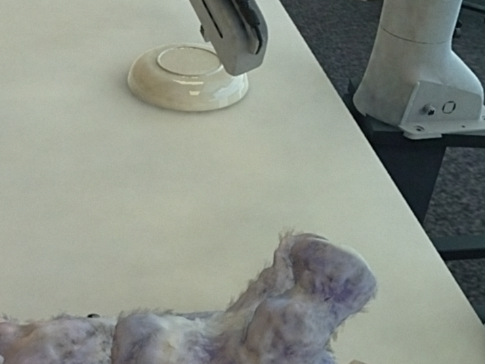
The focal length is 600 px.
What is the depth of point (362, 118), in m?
0.963
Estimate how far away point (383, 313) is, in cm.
55.7
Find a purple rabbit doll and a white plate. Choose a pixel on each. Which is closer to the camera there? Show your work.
Purple rabbit doll: pixel (278, 354), depth ≈ 37.0 cm
White plate: pixel (187, 89), depth ≈ 82.9 cm
Compare the depths: 37.0 < 82.9
Closer to the camera: purple rabbit doll
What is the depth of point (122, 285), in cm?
55.2
